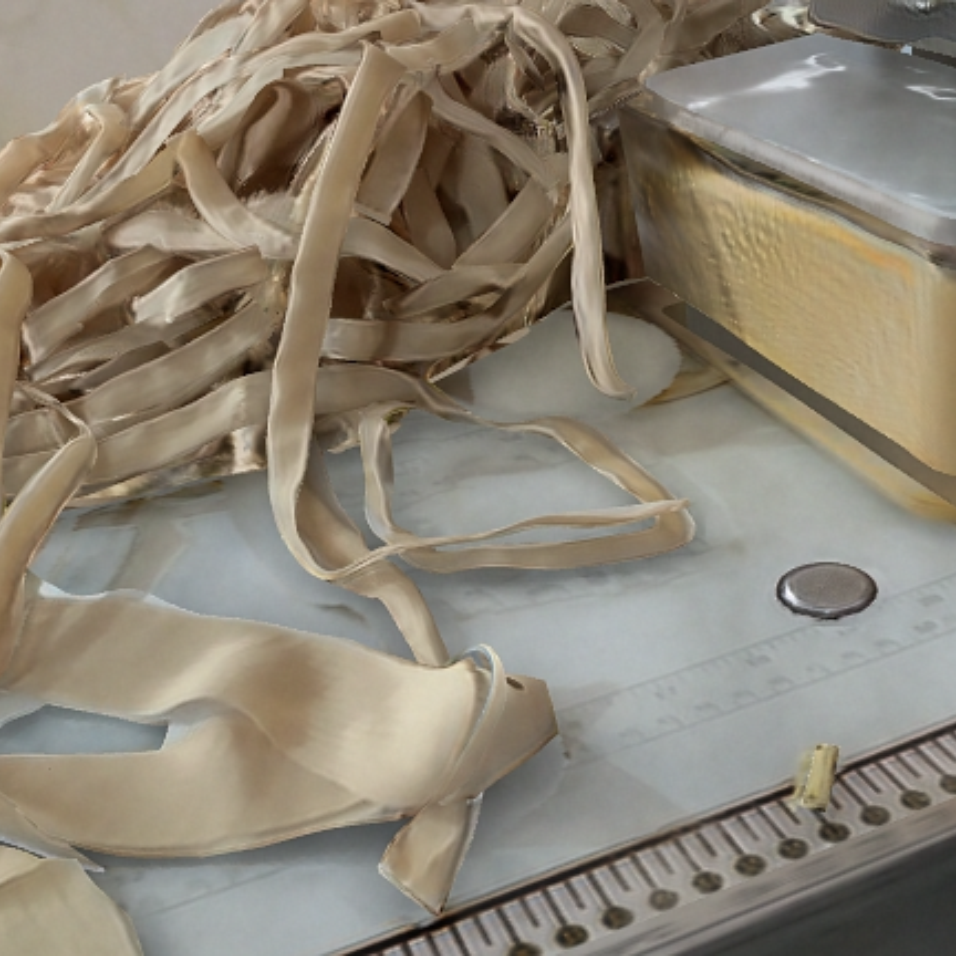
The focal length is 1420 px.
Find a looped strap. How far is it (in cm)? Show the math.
Position in the image: (667, 541)
Opposite edges: (423, 570), (694, 529)
Span in pixels = √((694 − 423)² + (570 − 529)²) = 274 px
True span ≈ 7.6 cm
Depth = focal length × true span ÷ span in pixels = 1420 × 7.6 ÷ 274 = 39.4 cm
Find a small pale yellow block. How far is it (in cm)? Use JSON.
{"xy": [819, 797], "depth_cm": 29.4}
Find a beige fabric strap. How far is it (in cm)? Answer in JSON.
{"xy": [443, 842], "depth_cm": 28.8}
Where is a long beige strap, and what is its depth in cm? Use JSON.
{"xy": [344, 186], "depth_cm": 44.8}
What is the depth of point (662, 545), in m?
0.39
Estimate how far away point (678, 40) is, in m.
0.55
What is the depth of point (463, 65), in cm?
52.4
